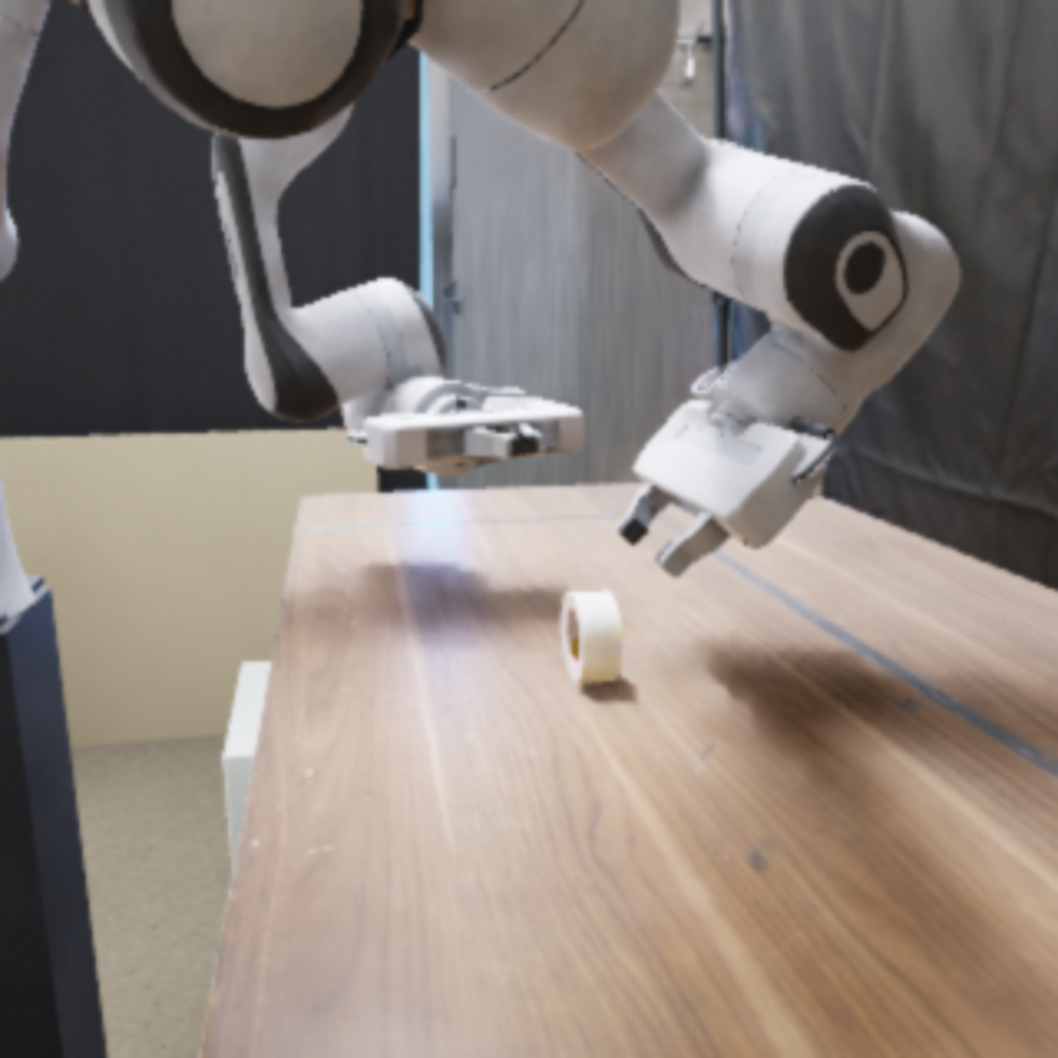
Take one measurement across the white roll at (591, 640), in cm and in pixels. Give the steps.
Physical size ≈ 6.2 cm
Endpoints: (591, 592), (591, 680)
Size in the image = 680 − 592 = 88 px
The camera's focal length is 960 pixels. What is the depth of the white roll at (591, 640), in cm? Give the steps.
Distance = focal length × physical size / size in the image = 960 × 6.2 / 88 = 67.6 cm
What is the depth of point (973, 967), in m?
0.41
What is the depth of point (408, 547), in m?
1.10
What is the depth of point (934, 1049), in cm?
36.1
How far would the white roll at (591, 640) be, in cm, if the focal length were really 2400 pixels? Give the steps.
Distance = focal length × physical size / size in the image = 2400 × 6.2 / 88 = 169.1 cm
